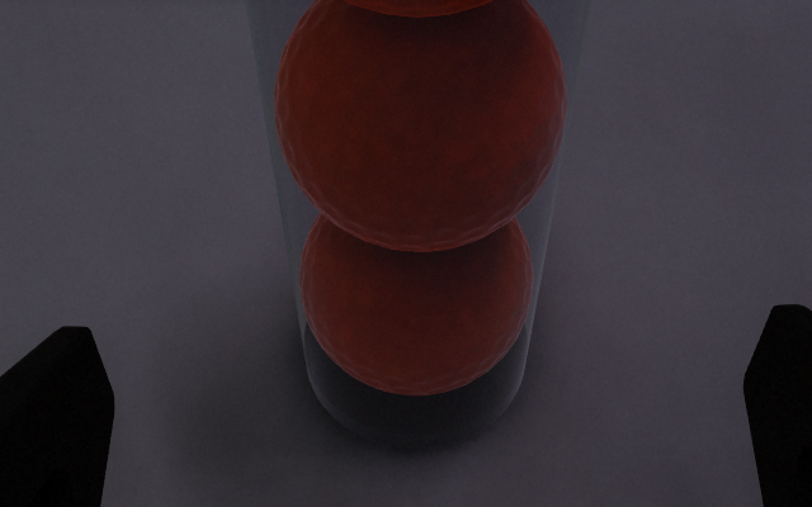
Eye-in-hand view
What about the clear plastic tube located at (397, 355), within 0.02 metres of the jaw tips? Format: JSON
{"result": false}
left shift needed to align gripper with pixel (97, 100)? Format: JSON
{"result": true}
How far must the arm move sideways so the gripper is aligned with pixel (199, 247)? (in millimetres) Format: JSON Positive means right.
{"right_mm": -50}
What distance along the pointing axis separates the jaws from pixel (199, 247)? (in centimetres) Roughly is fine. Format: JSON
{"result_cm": 8}
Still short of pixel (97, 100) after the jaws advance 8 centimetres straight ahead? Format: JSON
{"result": true}
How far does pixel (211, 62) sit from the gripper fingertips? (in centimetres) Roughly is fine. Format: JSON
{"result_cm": 17}
